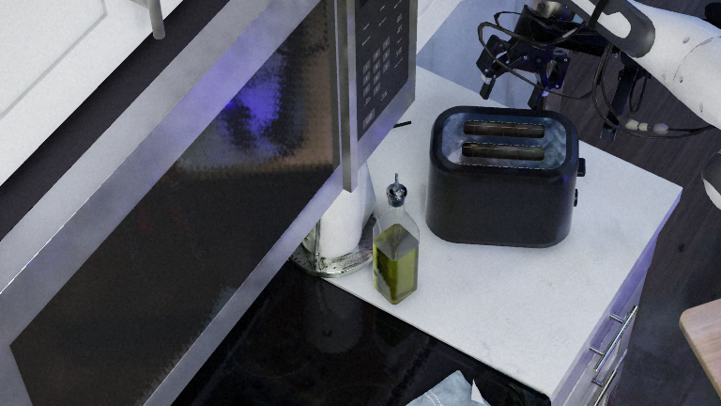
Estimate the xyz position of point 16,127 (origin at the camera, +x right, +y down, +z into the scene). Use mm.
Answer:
(-297, -65, 1257)

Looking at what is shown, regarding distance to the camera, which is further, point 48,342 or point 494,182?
point 494,182

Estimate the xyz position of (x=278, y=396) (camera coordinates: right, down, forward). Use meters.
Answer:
(-0.128, 0.300, 2.269)

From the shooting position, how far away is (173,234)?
145.2 cm

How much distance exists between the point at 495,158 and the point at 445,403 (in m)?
0.392

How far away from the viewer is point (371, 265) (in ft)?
7.924

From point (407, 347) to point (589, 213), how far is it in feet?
1.337

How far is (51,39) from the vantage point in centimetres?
125.5

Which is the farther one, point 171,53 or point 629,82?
point 629,82

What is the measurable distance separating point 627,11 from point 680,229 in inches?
63.75

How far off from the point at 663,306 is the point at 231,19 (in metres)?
2.247

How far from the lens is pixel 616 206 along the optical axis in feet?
8.149

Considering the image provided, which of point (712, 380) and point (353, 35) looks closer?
point (353, 35)

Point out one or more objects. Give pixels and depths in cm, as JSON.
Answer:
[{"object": "black toaster", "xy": [490, 186], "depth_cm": 230.8}, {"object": "paper towel holder", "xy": [331, 267], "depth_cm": 239.5}, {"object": "olive oil bottle", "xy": [401, 259], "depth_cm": 227.1}]

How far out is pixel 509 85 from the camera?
3300 mm

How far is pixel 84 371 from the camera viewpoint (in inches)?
55.68

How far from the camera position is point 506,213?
2.357 meters

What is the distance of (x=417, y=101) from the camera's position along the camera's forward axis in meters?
2.631
